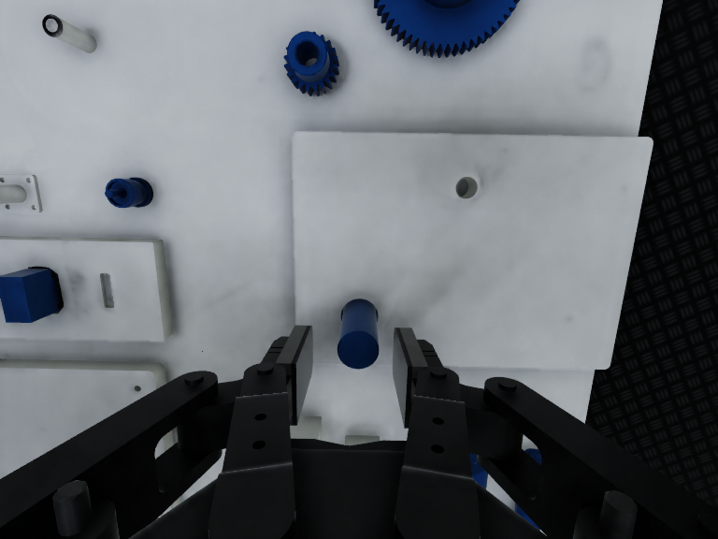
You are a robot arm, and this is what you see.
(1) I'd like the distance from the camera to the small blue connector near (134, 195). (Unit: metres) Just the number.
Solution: 0.159
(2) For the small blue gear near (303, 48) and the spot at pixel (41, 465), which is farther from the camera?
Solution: small blue gear near (303, 48)
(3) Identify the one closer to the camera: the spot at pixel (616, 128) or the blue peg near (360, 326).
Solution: blue peg near (360, 326)
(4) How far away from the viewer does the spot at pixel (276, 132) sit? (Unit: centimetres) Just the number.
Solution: 16.6
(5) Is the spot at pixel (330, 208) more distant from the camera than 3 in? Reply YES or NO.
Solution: YES
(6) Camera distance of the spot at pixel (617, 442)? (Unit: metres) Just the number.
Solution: 0.209
